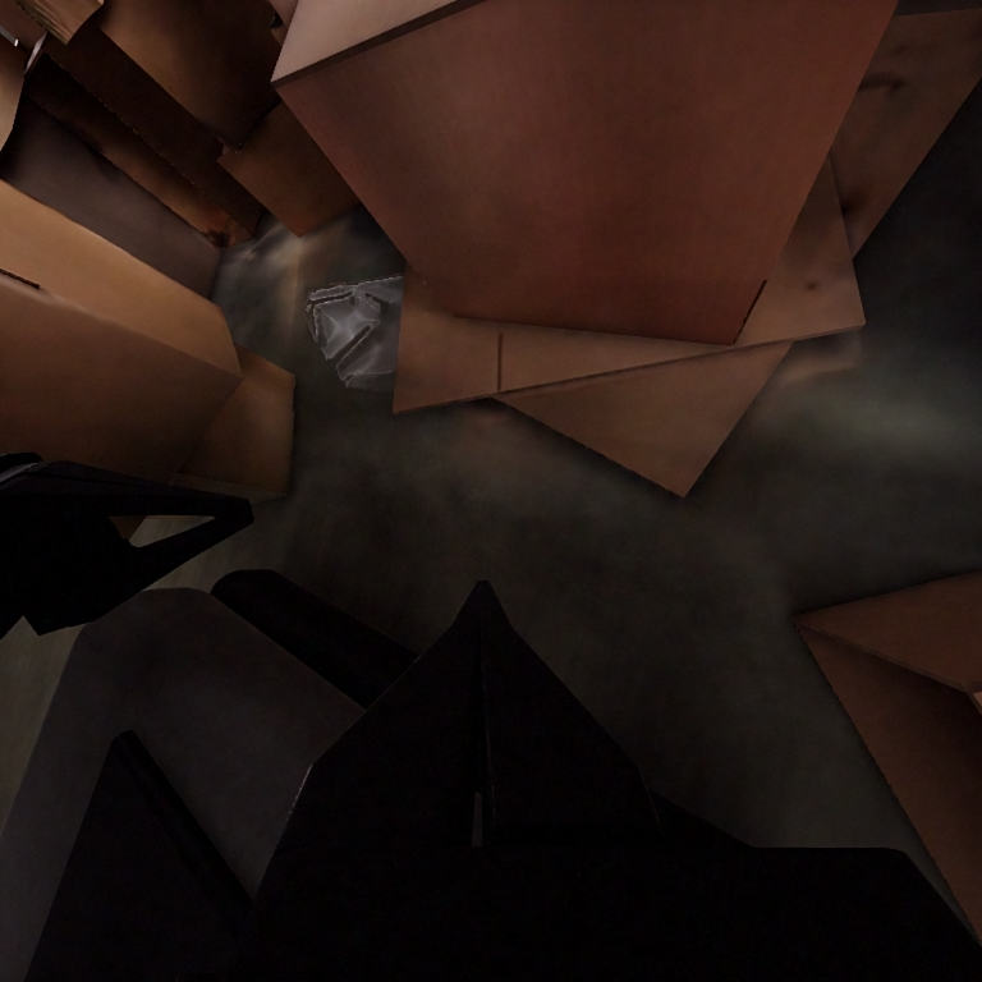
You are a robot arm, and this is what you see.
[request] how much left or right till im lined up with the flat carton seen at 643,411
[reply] In the left-right direction, the flat carton seen at 643,411 is displaced from the claw by 123 mm to the right.
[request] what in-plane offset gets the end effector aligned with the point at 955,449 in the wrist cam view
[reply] For a straight-on approach to the point at 955,449, shift the end effector 294 mm to the right and 20 mm up.
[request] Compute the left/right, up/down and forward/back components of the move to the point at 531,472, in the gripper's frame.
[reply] In the end effector's frame, the offset from the fingertips to the point at 531,472 is 43 mm to the right, 34 mm down and 203 mm forward.
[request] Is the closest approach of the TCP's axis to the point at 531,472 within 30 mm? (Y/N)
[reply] N
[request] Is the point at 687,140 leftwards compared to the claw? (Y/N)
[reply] N
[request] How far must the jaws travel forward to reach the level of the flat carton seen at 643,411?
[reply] Along where the gripper points, the separation between its tips and the flat carton seen at 643,411 is 167 mm.
